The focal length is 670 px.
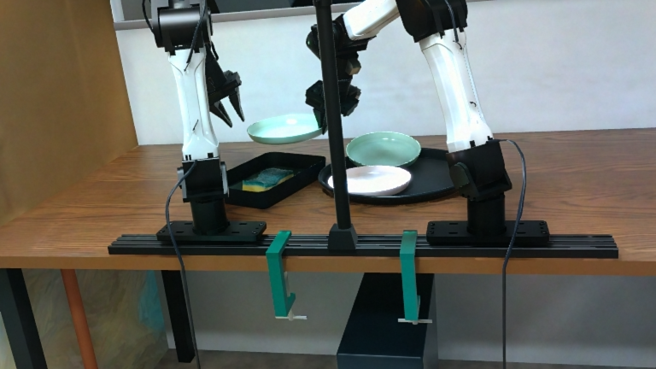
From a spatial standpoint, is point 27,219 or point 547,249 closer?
point 547,249

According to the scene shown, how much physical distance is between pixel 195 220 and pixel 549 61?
105.8cm

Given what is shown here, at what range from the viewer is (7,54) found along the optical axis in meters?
1.525

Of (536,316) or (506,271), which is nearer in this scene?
(506,271)

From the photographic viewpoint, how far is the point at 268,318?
7.246ft

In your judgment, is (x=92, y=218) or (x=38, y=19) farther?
(x=38, y=19)

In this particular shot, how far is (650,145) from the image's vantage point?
63.41 inches

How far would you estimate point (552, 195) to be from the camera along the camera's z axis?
1362 mm

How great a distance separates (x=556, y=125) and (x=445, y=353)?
2.627 ft

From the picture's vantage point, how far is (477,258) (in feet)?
3.675

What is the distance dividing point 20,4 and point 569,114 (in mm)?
1407

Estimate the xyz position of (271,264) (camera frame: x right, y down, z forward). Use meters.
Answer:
(-0.099, 0.139, 1.158)

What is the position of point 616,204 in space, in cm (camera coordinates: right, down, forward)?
(55.5, 3.9, 128.5)

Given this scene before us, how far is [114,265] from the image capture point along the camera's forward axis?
1.273 m

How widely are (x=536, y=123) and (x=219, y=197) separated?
0.992 metres

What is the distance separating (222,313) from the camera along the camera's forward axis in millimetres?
2240

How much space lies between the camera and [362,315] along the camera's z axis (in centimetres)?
160.4
